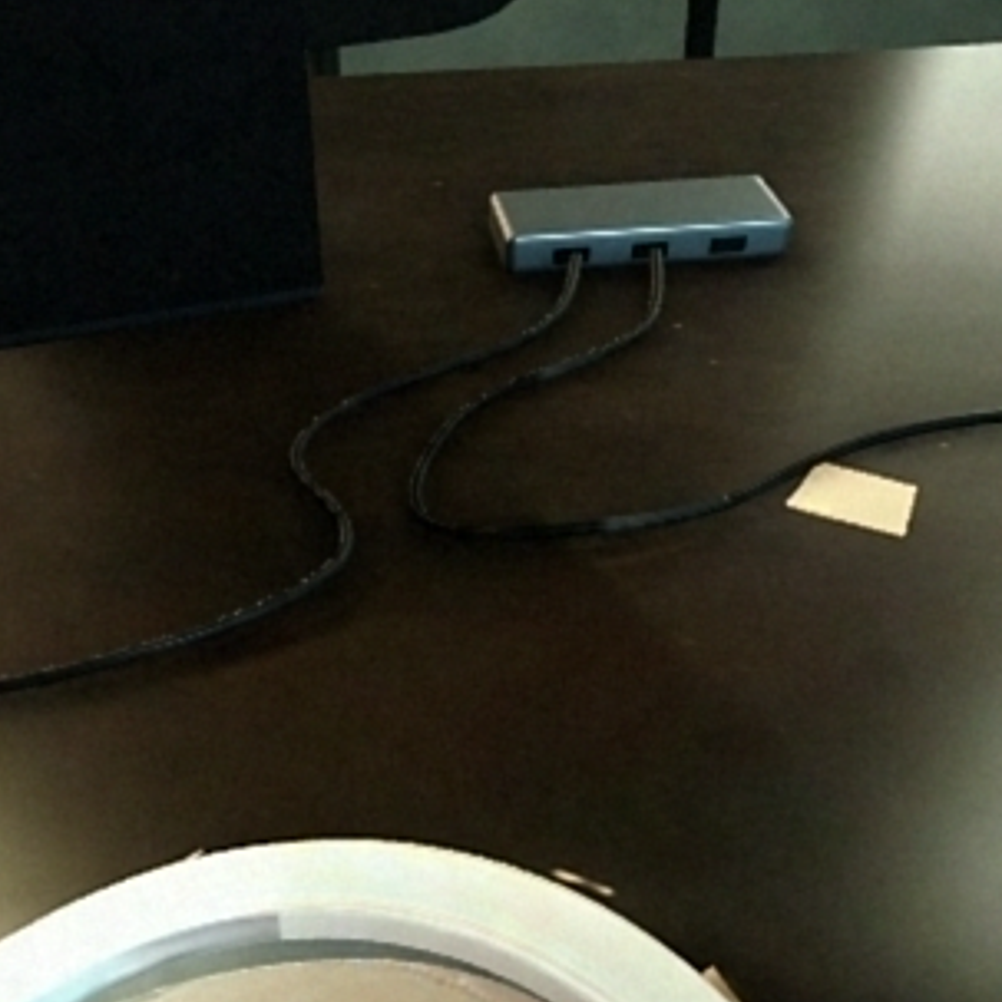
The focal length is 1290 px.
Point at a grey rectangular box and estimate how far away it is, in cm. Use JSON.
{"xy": [669, 206], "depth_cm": 49.6}
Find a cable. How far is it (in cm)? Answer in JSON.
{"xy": [795, 467], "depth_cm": 38.6}
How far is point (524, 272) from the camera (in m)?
0.492
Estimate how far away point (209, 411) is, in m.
0.429
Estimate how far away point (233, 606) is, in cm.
35.3
